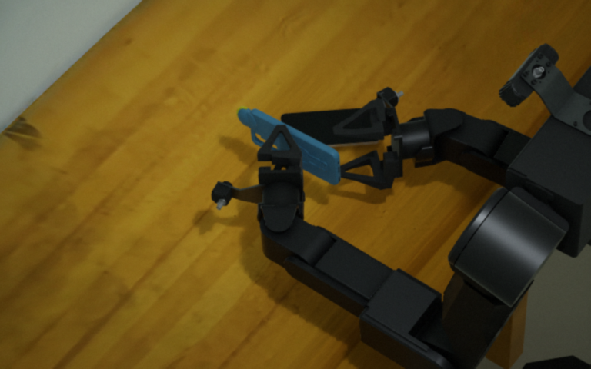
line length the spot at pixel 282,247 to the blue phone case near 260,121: 0.24 metres
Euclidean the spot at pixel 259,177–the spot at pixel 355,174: 0.19 metres
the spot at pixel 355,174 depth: 3.20 metres
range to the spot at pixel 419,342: 2.91 metres
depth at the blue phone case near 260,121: 3.17 metres
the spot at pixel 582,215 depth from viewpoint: 2.61 metres
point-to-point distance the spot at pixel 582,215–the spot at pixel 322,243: 0.53 metres
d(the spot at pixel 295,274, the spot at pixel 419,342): 0.23 metres
